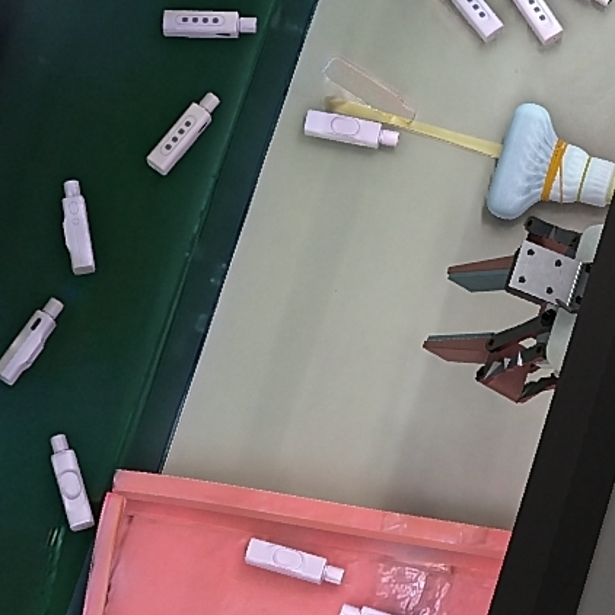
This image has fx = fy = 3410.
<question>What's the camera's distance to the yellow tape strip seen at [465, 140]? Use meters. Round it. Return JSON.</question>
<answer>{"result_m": 2.0}</answer>
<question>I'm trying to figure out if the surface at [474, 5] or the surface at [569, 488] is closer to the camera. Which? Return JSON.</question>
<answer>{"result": "surface at [569, 488]"}</answer>
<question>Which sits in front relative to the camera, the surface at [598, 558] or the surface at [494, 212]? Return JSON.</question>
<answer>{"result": "surface at [598, 558]"}</answer>
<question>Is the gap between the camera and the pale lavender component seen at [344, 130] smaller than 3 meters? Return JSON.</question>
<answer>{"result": true}</answer>
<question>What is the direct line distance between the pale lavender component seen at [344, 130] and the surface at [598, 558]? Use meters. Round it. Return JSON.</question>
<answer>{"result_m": 0.9}</answer>
